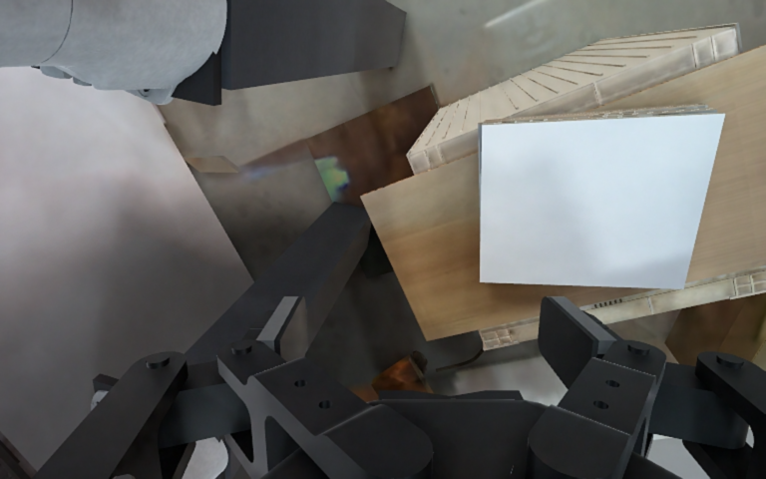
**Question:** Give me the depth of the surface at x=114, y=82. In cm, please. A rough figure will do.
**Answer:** 33

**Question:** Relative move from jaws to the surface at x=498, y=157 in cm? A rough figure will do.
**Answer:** 14 to the right, then 5 up, then 42 forward

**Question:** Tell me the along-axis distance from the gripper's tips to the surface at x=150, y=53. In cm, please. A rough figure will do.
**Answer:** 21

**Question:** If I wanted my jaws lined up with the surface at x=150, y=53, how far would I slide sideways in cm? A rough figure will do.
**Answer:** 20 to the left

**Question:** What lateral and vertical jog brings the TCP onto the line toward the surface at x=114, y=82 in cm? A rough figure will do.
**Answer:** 23 to the left, then 11 up

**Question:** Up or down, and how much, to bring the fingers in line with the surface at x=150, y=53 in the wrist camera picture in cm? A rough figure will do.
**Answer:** 13 up

